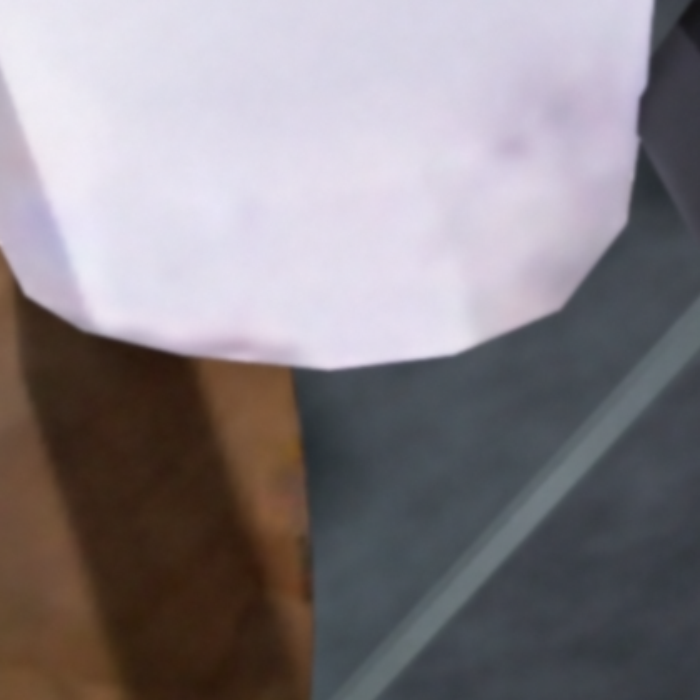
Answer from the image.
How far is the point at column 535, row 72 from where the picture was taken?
Somewhere near 5.0 inches.

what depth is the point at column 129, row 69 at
Approximately 5.0 inches.

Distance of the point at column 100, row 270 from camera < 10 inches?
Yes.

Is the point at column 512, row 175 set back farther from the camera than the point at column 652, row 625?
No.

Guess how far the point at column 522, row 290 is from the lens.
About 5.4 inches from the camera.

